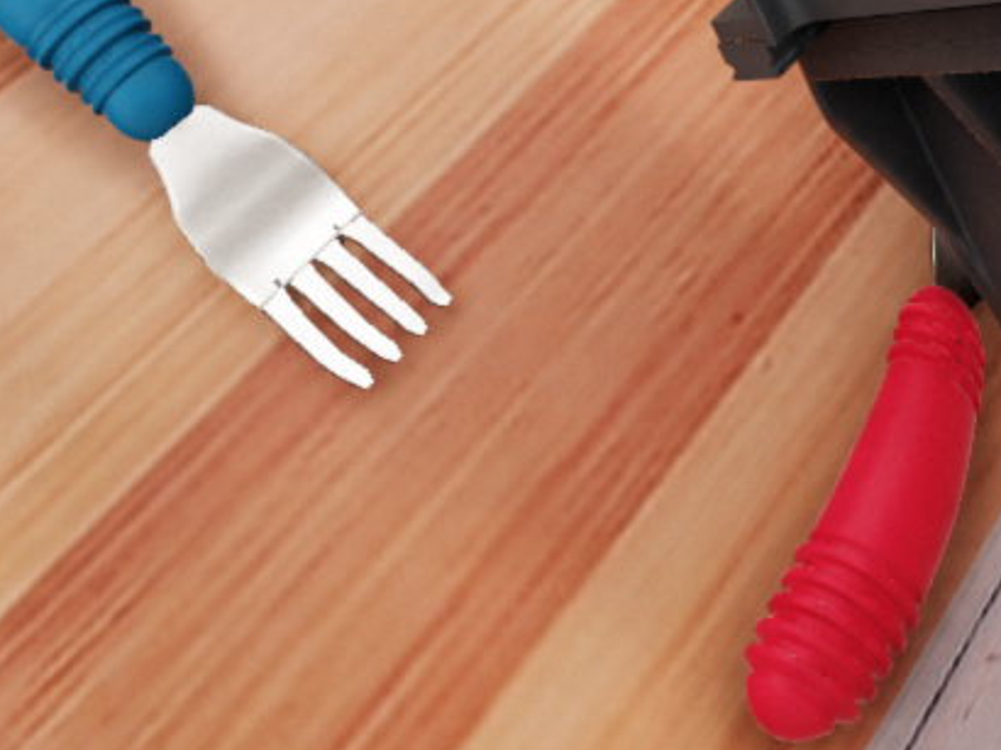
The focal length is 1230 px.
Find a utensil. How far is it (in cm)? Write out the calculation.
Location: (833, 587)
Edges: (839, 475), (952, 525)
Size in pixels = √((952 − 839)² + (525 − 475)²) = 124 px
True size ≈ 2.0 cm
Distance = focal length × true size / size in pixels = 1230 × 2.0 / 124 = 19.8 cm
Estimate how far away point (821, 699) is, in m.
0.187
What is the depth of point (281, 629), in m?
0.187
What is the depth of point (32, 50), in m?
0.197
